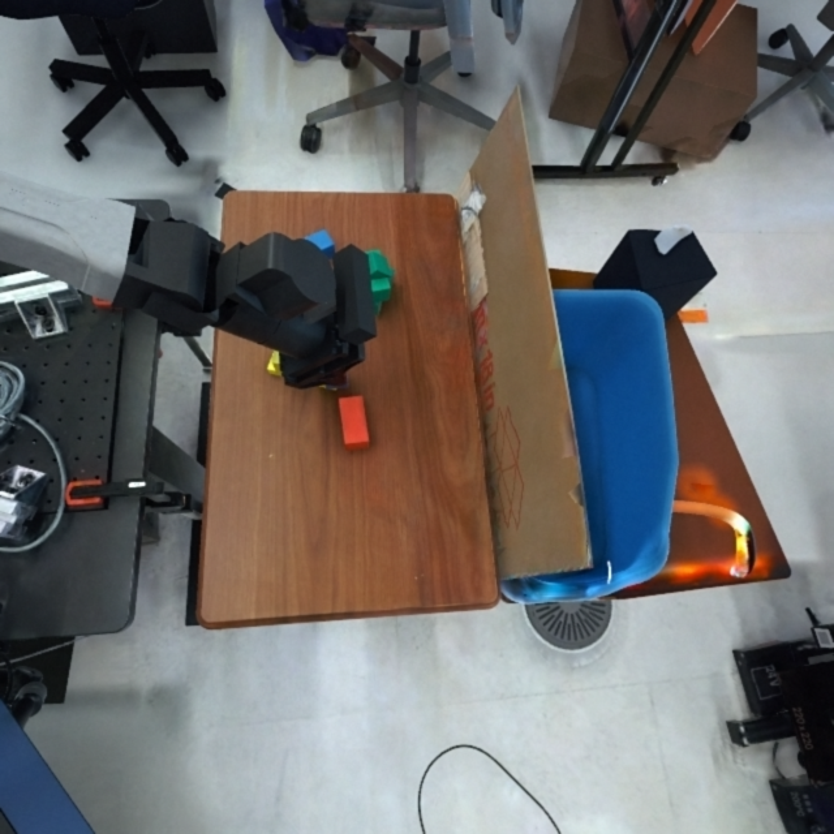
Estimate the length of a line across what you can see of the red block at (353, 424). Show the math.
Real size ≈ 6.4 cm
Edge pixels: (350, 397), (357, 449)
Size in pixels = sqrt((357 - 350)^2 + (449 - 397)^2) = 52 px
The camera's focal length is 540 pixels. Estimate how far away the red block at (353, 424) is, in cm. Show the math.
Distance = focal length * real size / size in pixels = 540 * 6.4 / 52 = 66.5 cm
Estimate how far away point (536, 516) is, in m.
0.594
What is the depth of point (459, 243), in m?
0.798
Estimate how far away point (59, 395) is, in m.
0.682
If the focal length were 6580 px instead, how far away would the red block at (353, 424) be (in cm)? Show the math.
Distance = focal length * real size / size in pixels = 6580 * 6.4 / 52 = 809.8 cm
